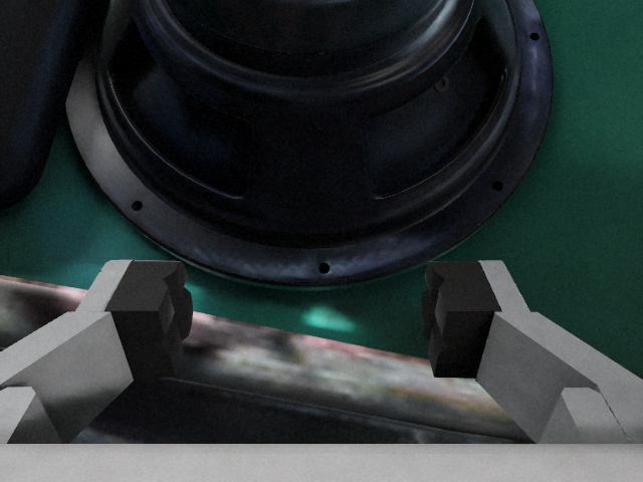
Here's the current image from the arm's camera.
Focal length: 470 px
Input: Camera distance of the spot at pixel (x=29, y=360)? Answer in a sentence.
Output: The depth of the spot at pixel (x=29, y=360) is 7.2 cm.
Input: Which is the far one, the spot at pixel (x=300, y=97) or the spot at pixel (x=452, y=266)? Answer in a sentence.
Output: For the spot at pixel (x=300, y=97) versus the spot at pixel (x=452, y=266), the deeper object is the spot at pixel (x=300, y=97).
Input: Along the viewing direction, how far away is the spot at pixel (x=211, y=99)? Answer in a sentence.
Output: The estimated depth of the spot at pixel (x=211, y=99) from the camera is 15.0 cm.
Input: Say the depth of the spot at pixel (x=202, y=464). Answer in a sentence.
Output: The range from the camera to the spot at pixel (x=202, y=464) is 5.0 cm.
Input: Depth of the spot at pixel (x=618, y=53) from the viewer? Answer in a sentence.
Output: The spot at pixel (x=618, y=53) is at a depth of 21.6 cm.
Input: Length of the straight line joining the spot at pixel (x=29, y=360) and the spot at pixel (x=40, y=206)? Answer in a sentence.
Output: The distance from the spot at pixel (x=29, y=360) to the spot at pixel (x=40, y=206) is 14.1 cm.
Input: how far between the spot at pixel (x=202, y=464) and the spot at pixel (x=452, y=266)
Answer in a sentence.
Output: Measured in 3D, the distance from the spot at pixel (x=202, y=464) to the spot at pixel (x=452, y=266) is 6.0 cm.
